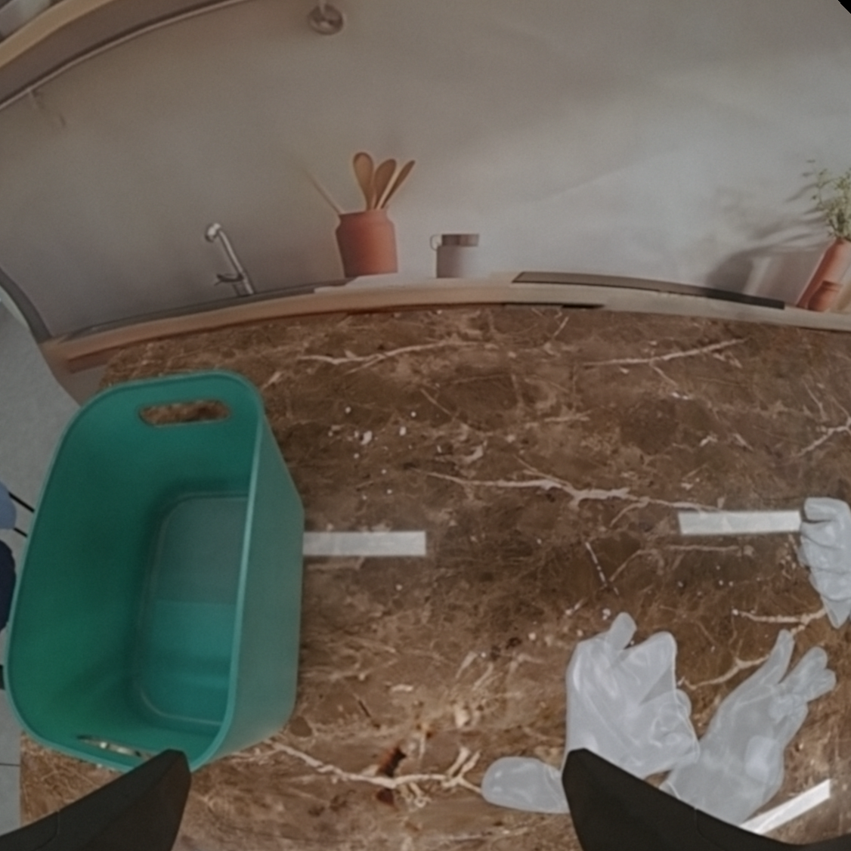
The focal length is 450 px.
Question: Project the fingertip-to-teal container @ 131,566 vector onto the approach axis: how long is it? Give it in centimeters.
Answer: 26.6

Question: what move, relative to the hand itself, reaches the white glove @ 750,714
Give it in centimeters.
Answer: 31.7 to the right, 15.4 down, 15.0 forward

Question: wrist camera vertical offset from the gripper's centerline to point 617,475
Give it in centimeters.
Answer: 3.5 up

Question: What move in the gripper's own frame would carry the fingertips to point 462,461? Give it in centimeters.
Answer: 7.9 to the right, 4.5 up, 32.5 forward

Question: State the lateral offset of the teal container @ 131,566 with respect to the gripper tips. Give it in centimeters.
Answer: 21.1 to the left

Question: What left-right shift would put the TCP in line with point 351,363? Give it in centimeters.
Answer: 2.3 to the left

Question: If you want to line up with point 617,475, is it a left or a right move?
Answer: right

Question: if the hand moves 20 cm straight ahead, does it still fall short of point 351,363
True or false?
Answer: True.

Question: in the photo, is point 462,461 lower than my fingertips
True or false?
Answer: False.

